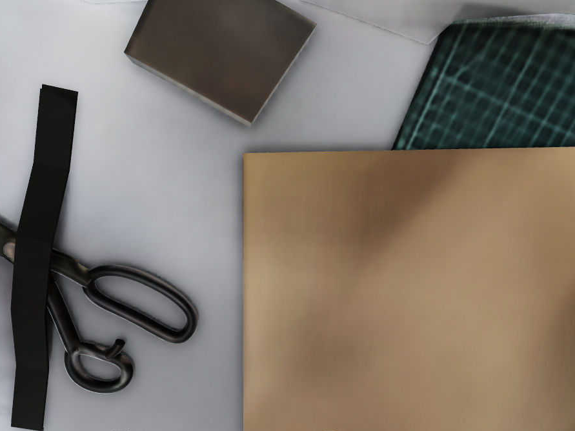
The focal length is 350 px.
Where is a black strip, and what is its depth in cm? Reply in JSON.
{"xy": [50, 146], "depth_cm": 24.4}
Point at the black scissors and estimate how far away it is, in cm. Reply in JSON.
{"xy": [86, 276], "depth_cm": 25.3}
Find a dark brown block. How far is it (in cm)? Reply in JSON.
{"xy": [244, 76], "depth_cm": 21.9}
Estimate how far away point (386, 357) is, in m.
0.273
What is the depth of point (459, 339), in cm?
27.0
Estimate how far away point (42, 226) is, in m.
0.243
